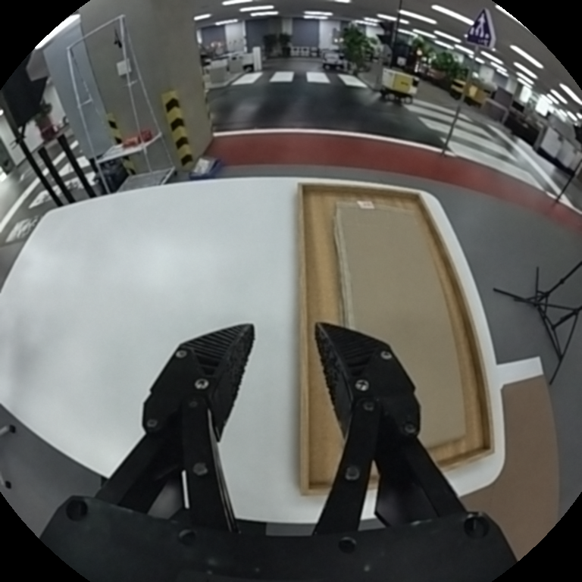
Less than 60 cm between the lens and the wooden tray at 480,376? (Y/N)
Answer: Y
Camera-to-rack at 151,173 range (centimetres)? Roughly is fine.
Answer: 154
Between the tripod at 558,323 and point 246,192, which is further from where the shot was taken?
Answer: tripod at 558,323
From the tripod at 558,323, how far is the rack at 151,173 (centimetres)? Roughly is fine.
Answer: 318
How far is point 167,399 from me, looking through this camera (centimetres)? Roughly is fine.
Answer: 7
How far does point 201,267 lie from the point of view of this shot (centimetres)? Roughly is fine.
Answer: 37
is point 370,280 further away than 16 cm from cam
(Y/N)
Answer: Y
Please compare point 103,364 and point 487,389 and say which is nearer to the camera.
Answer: point 487,389
